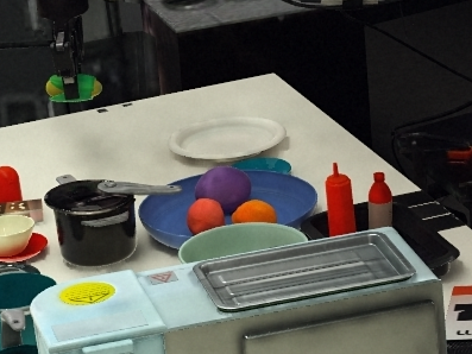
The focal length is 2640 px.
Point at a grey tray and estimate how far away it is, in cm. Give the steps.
Location: (239, 286)
Opposite edges: (204, 288), (401, 253)
Span in pixels = √((401 - 204)² + (288 - 253)²) = 200 px
True span ≈ 23.0 cm
Distance = focal length × true span / span in pixels = 2640 × 23.0 / 200 = 303.6 cm
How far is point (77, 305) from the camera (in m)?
2.967
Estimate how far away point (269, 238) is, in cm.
344.4
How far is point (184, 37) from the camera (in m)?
5.308
